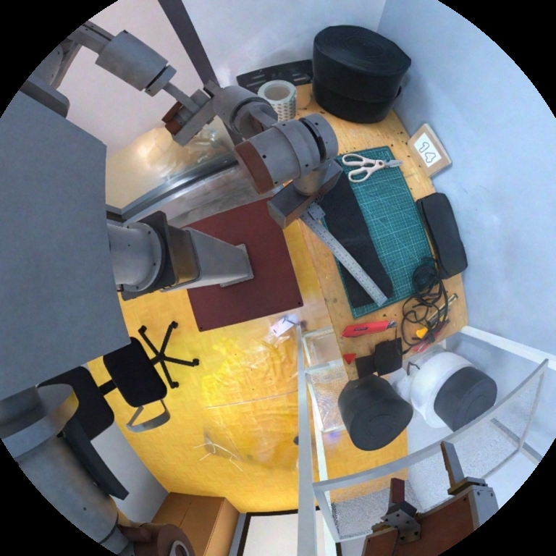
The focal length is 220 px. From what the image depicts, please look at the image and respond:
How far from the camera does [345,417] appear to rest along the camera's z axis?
1.832ft

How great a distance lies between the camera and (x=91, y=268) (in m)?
0.178

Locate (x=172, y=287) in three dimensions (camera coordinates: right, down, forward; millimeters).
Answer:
(-272, 25, 525)

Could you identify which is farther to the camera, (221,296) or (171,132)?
(221,296)

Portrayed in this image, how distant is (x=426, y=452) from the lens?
21.2 cm

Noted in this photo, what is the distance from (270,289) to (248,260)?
0.591 ft

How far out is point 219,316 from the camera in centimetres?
110.4

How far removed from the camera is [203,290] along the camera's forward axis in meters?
1.107

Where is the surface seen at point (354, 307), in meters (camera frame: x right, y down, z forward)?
(0.204, 0.078, 0.563)

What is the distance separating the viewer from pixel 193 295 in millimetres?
1111

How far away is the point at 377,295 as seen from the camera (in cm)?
50.0

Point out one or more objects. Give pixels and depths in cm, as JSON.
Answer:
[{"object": "wooden sign board", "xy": [421, 148], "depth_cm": 48.7}, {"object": "black roll", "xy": [360, 48], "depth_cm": 32.1}, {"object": "green cutting mat", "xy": [386, 221], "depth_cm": 55.3}, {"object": "office chair", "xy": [129, 361], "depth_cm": 102.0}, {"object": "silver metal ruler", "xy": [357, 269], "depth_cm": 50.7}]

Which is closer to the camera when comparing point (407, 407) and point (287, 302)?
point (407, 407)

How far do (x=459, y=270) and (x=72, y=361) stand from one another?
817mm

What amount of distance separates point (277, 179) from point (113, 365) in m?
1.462

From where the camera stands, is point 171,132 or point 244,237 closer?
point 171,132

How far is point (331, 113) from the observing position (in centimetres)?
54.5

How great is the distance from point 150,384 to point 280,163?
1313 millimetres
